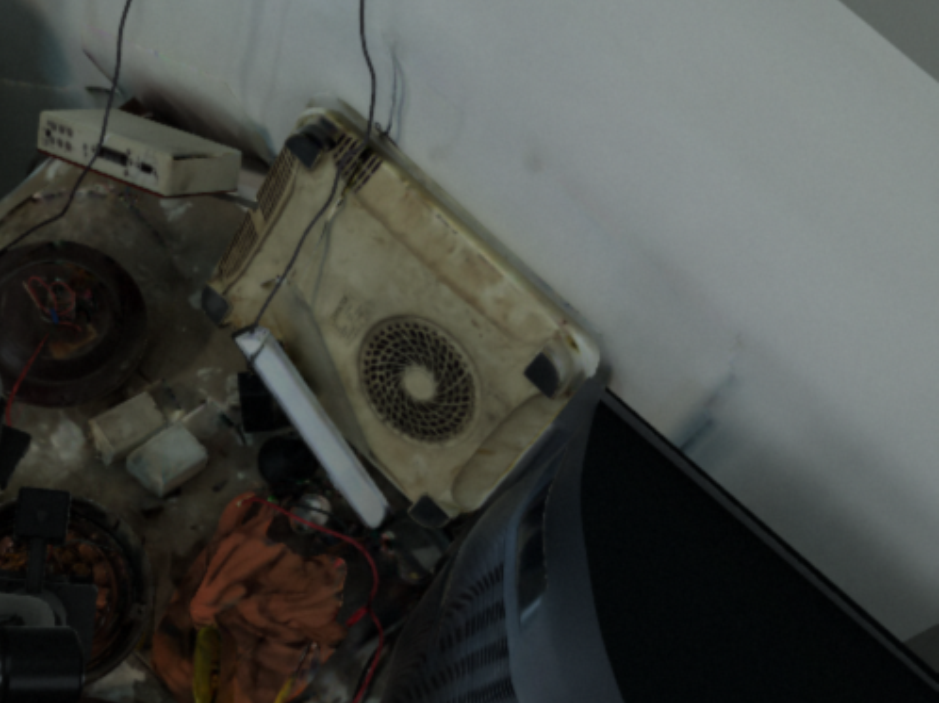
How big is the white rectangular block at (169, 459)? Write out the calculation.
Physical size ≈ 7.6 cm
Edges: (137, 482), (197, 439)
Size in the image = √((197 - 137)² + (482 - 439)²) = 74 px
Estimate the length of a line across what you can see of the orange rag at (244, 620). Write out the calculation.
Physical size ≈ 16.6 cm
Edges: (185, 575), (315, 674)
Size in the image = √((315 - 185)² + (674 - 575)²) = 163 px
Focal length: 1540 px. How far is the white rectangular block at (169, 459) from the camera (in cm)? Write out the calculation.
Depth = focal length × physical size / size in the image = 1540 × 7.6 / 74 = 158.2 cm
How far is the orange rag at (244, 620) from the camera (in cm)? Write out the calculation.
Depth = focal length × physical size / size in the image = 1540 × 16.6 / 163 = 156.8 cm
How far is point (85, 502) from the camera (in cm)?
151.4
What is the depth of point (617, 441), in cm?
114.3
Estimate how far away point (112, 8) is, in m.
1.68
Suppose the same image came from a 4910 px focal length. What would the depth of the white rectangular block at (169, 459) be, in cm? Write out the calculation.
Depth = focal length × physical size / size in the image = 4910 × 7.6 / 74 = 504.3 cm
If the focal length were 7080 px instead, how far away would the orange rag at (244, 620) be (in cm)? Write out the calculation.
Depth = focal length × physical size / size in the image = 7080 × 16.6 / 163 = 721.0 cm
